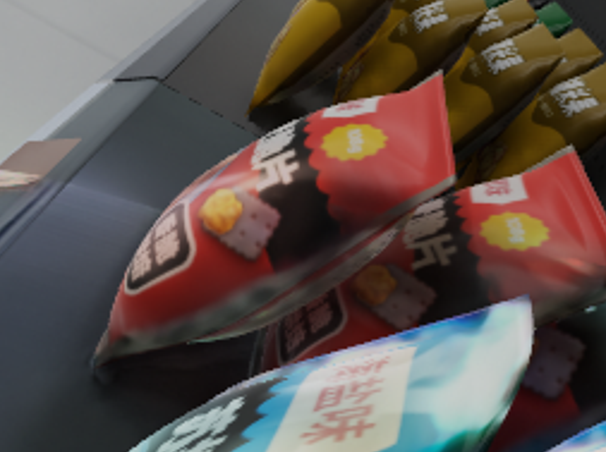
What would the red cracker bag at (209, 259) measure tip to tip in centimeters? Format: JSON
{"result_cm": 16.0}
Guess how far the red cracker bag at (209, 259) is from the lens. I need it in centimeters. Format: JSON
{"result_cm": 38.1}
